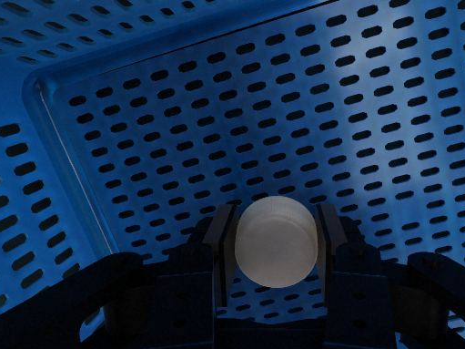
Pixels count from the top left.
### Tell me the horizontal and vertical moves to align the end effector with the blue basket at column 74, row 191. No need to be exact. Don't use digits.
Left nine centimetres and up one centimetre.

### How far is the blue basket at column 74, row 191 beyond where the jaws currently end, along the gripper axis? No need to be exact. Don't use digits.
Two centimetres.

